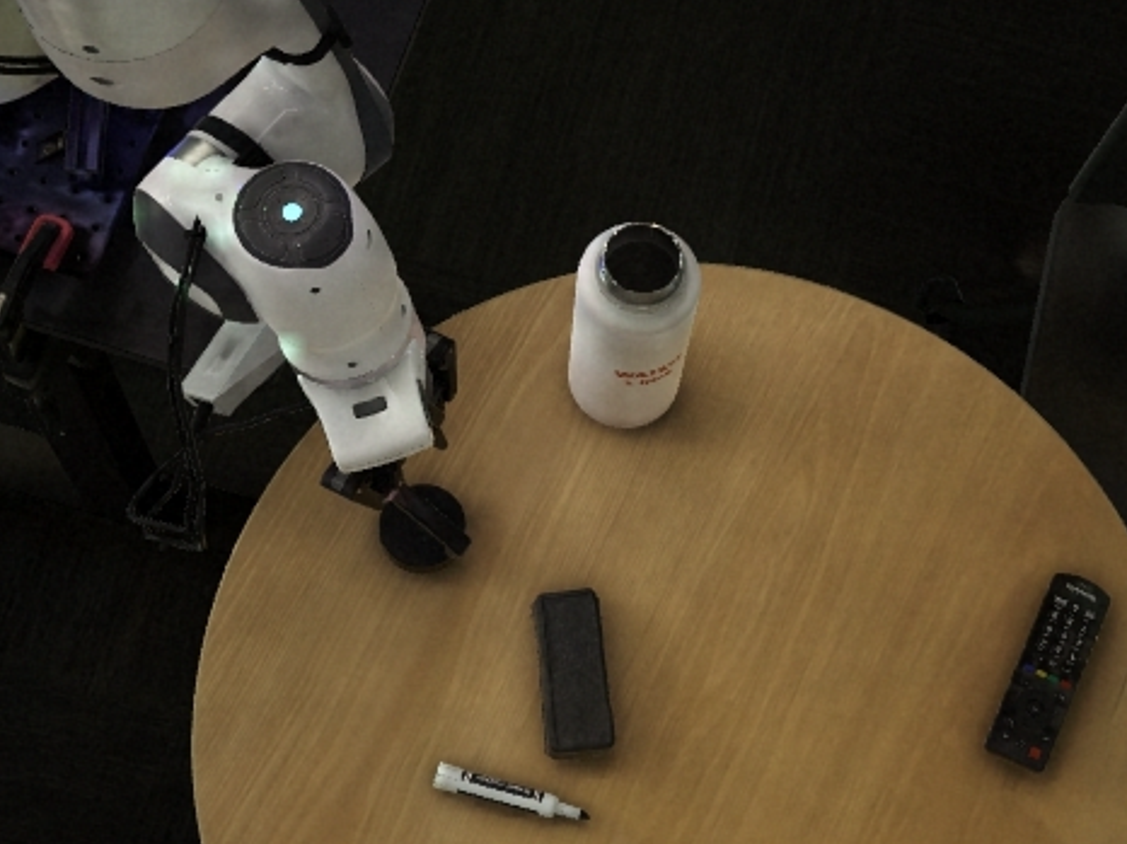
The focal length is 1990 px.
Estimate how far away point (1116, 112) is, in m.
2.563
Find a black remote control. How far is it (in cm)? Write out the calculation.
Pixel: (1062, 617)
Endpoints: (1011, 763), (1085, 578)
Size in the image = sqrt((1085 - 1011)^2 + (763 - 578)^2) = 199 px
Actual size ≈ 16.2 cm
Depth = focal length * actual size / size in the image = 1990 * 16.2 / 199 = 162.0 cm
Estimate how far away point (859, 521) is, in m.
1.604
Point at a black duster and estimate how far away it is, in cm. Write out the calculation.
Pixel: (567, 615)
Endpoints: (563, 592), (581, 758)
Size in the image = sqrt((581 - 563)^2 + (758 - 592)^2) = 167 px
Actual size ≈ 12.7 cm
Depth = focal length * actual size / size in the image = 1990 * 12.7 / 167 = 151.3 cm
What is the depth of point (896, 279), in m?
2.453
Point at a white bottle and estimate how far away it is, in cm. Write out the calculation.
Pixel: (610, 339)
Endpoints: (573, 315), (691, 335)
Size in the image = sqrt((691 - 573)^2 + (335 - 315)^2) = 120 px
Actual size ≈ 8.9 cm
Depth = focal length * actual size / size in the image = 1990 * 8.9 / 120 = 147.6 cm
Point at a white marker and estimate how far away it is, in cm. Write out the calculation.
Pixel: (455, 782)
Endpoints: (435, 774), (589, 815)
Size in the image = sqrt((589 - 435)^2 + (815 - 774)^2) = 159 px
Actual size ≈ 11.9 cm
Depth = focal length * actual size / size in the image = 1990 * 11.9 / 159 = 148.9 cm
